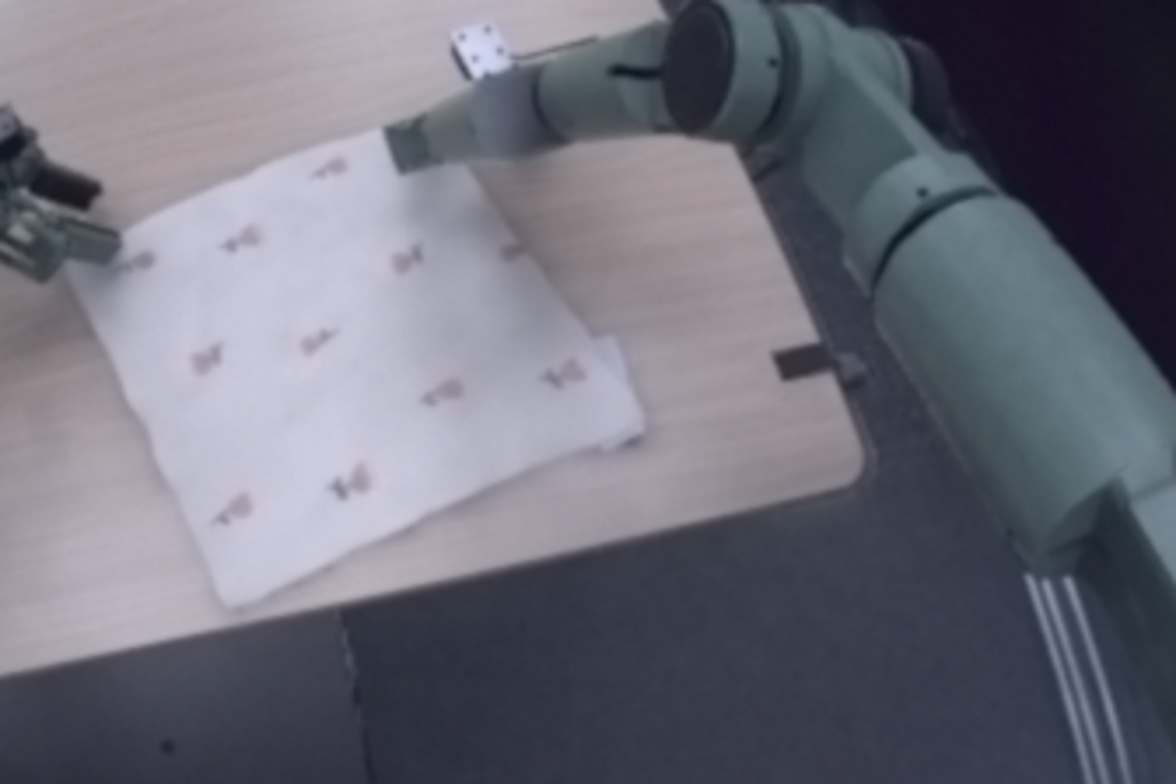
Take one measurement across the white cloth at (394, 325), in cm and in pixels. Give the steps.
Actual size ≈ 26.7 cm
Opposite edges: (147, 433), (535, 264)
Size in pixels = √((535 − 147)² + (433 − 264)²) = 423 px
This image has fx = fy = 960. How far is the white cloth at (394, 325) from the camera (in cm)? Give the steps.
Distance = focal length × actual size / size in pixels = 960 × 26.7 / 423 = 60.6 cm
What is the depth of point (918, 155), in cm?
25.1
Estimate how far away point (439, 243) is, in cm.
60.8
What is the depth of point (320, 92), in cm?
65.2
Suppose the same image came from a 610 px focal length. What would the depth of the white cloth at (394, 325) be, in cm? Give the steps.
Distance = focal length × actual size / size in pixels = 610 × 26.7 / 423 = 38.5 cm
